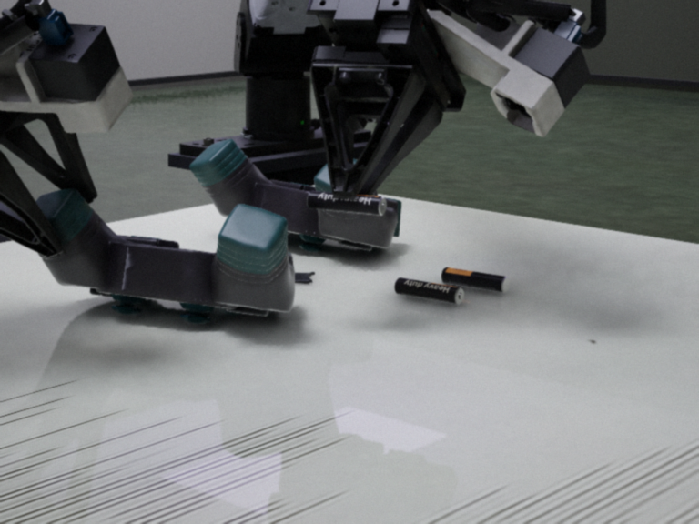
depth to the black battery seen at (360, 205) (centimeters): 74.7
estimated depth of the u-shaped gadget seen at (143, 264) (centimeters): 76.9
point (578, 233) vs point (161, 482) closest: point (161, 482)
point (556, 105) camera depth (centimeters): 74.0
point (313, 267) z distance from camera (centimeters): 91.1
